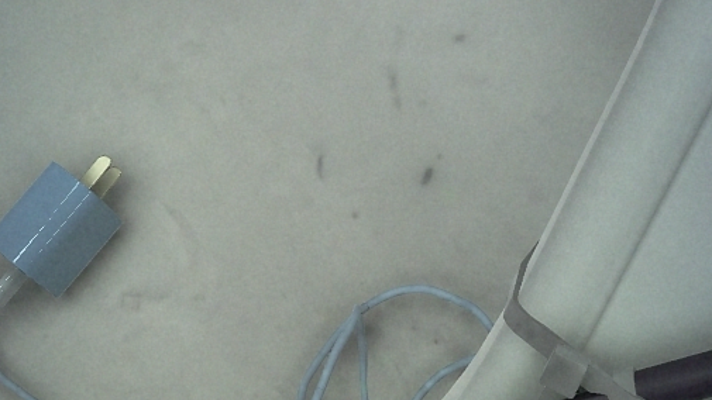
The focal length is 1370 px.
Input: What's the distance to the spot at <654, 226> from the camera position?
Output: Approx. 21.5 cm.
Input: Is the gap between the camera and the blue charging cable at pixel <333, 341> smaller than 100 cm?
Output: Yes.
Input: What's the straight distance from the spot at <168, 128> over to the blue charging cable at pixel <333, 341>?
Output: Approx. 12.3 cm.
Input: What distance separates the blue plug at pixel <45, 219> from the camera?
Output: Approx. 54.1 cm.
